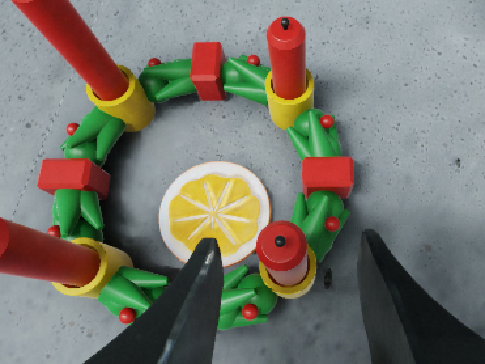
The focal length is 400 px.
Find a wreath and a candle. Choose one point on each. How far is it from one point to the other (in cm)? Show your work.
Wreath: pixel (249, 76), depth ~ 20.3 cm
Candle: pixel (281, 238), depth ~ 11.8 cm
Offset in the image plane ~ 7.4 cm
Depth offset = 20.3 - 11.8 = 8.5 cm
Straight-line distance = sqrt(offset in the image plane**2 + depth offset**2) = sqrt(7.4**2 + 8.5**2) = 11.3 cm
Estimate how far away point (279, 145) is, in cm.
21.5
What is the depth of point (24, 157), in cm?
21.4
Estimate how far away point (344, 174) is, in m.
0.183
